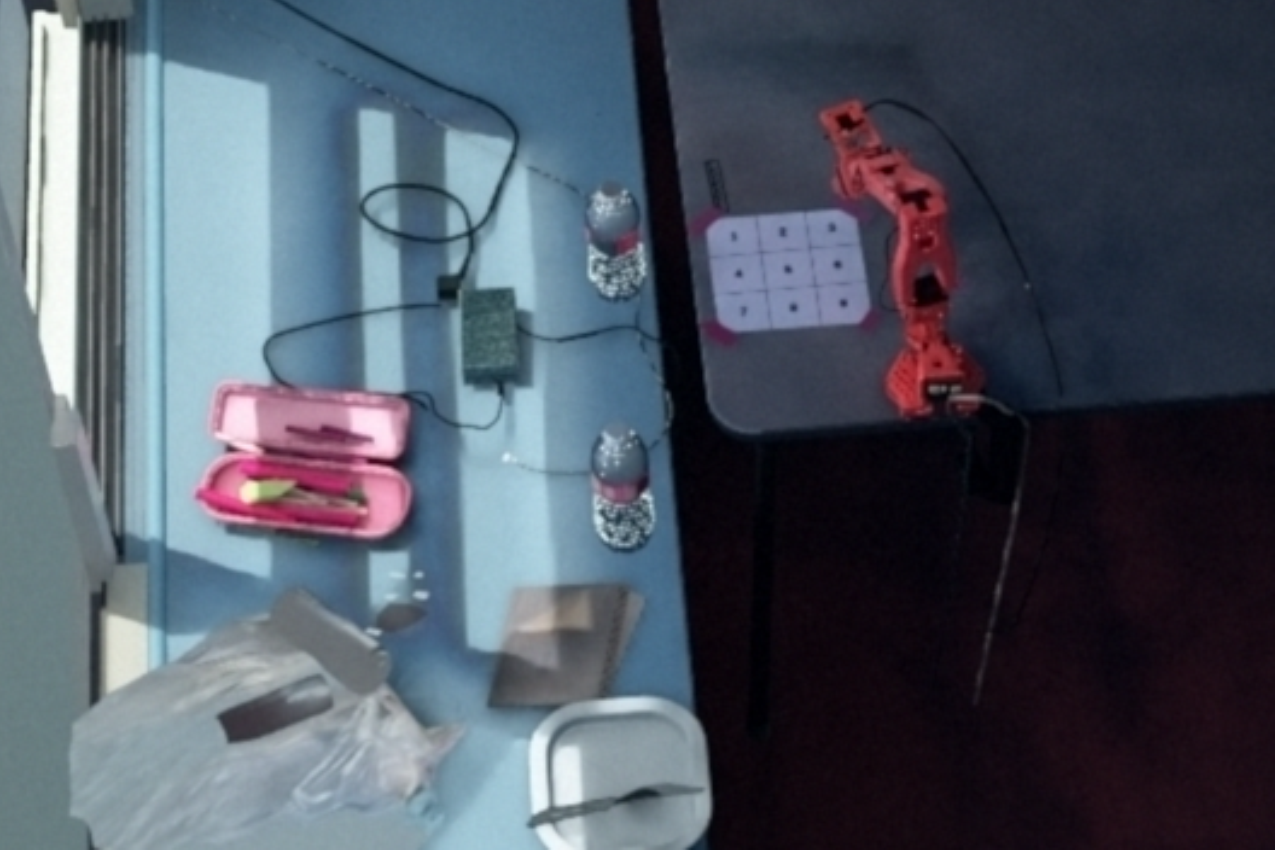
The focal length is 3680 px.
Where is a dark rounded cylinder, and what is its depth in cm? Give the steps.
Pixel: (259, 713)
Edges: (224, 731), (330, 689)
Apparent span = √((330 - 224)² + (731 - 689)²) = 114 px
Physical span ≈ 12.3 cm
Distance = focal length · physical span / apparent span = 3680 · 12.3 / 114 = 397.1 cm
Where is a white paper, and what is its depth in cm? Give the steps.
Pixel: (800, 249)
Edges: (712, 278), (864, 263)
Apparent span = √((864 - 712)² + (278 - 263)²) = 153 px
Physical span ≈ 18.2 cm
Distance = focal length · physical span / apparent span = 3680 · 18.2 / 153 = 437.8 cm
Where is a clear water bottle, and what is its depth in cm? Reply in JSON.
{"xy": [619, 486], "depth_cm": 408.0}
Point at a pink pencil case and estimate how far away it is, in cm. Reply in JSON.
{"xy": [276, 421], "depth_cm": 432.1}
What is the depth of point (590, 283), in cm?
445.8
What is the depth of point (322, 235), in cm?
454.1
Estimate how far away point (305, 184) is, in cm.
459.8
